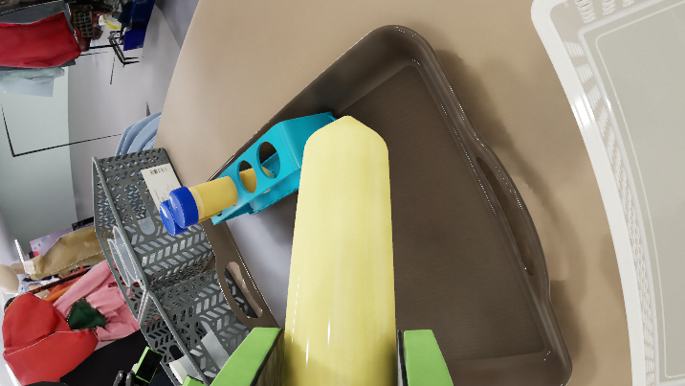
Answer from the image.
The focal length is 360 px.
The lateral move that lines the hand up with the test tube @ column 221, row 190 is 12 centimetres left.
In the camera picture, the jaws need to travel toward the test tube @ column 221, row 190 by going up.
